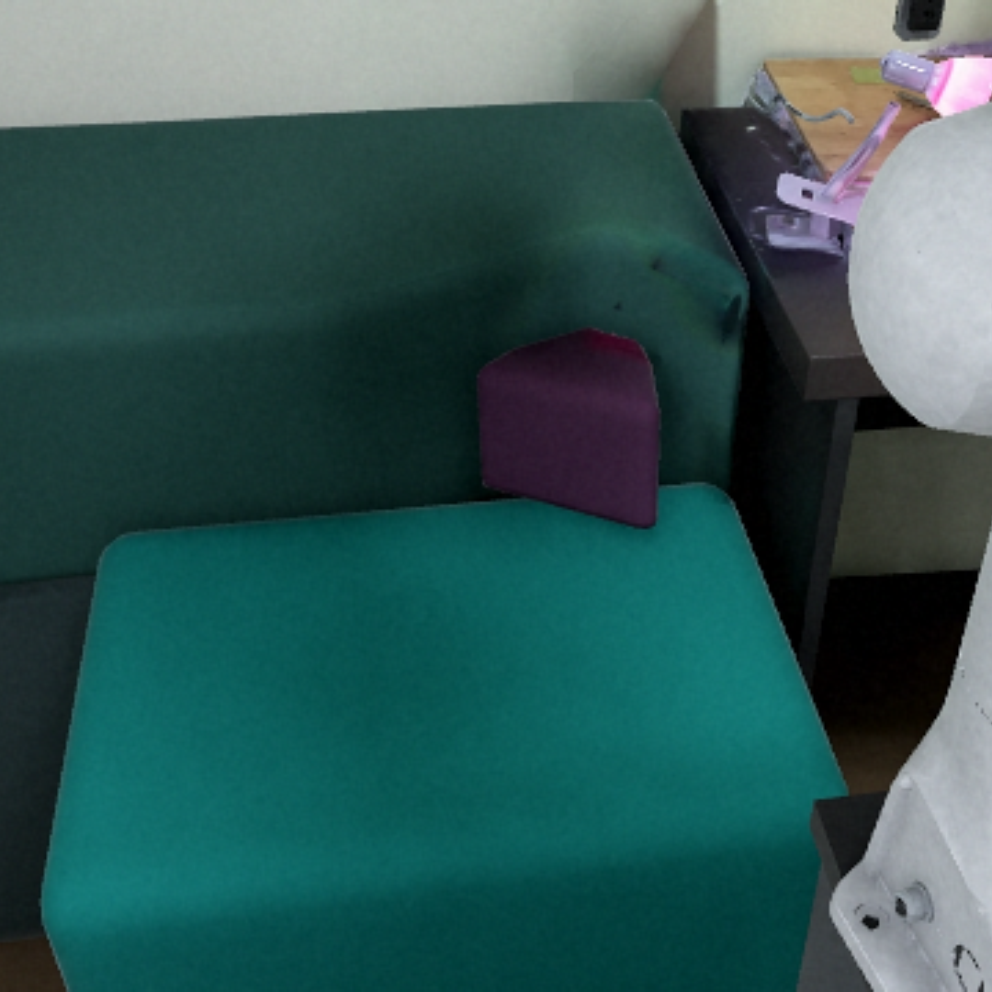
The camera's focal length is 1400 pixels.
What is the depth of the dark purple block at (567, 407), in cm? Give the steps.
Actual span ≈ 15.5 cm
Endpoints: (567, 334), (567, 509)
Apparent span = 509 - 334 = 175 px
Depth = focal length · actual span / apparent span = 1400 · 15.5 / 175 = 124.0 cm
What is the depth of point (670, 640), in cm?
107.5
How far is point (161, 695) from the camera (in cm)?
101.2
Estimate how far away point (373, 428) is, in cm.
118.0
